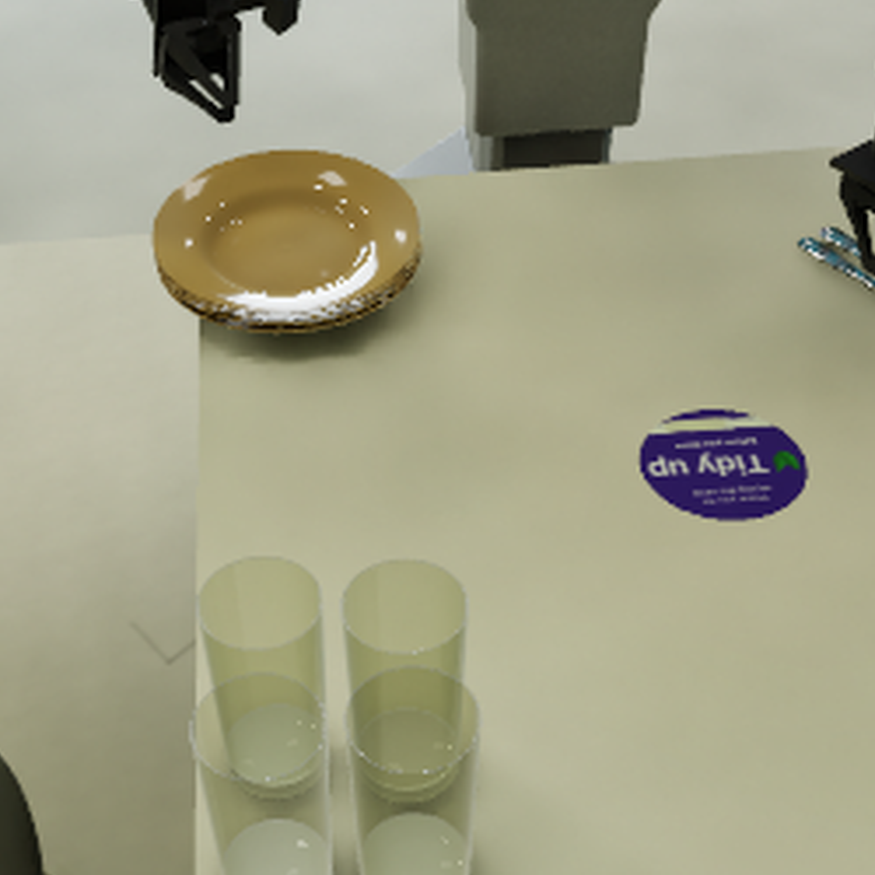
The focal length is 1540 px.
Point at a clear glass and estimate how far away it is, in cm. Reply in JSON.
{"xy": [246, 768], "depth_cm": 87.0}
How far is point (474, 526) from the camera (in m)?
1.09
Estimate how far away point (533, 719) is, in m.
0.97
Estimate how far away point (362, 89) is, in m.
2.97
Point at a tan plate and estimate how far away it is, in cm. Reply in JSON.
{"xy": [358, 232], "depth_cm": 131.2}
